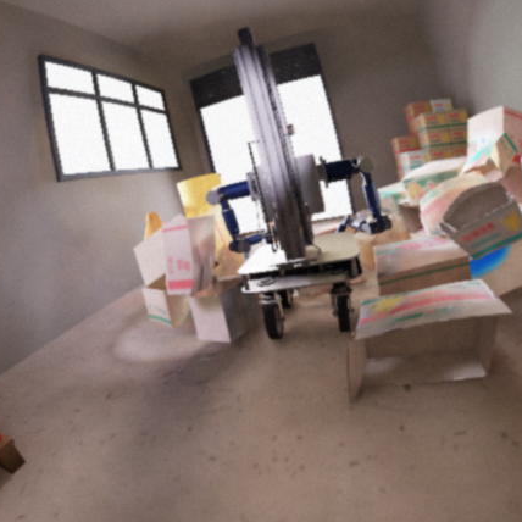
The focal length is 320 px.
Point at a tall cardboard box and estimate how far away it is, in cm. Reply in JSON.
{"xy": [193, 238], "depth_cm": 134.4}
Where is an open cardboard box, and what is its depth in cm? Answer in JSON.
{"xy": [451, 329], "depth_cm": 94.3}
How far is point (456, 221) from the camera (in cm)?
120.6
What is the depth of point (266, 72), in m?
1.137
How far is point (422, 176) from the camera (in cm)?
179.6
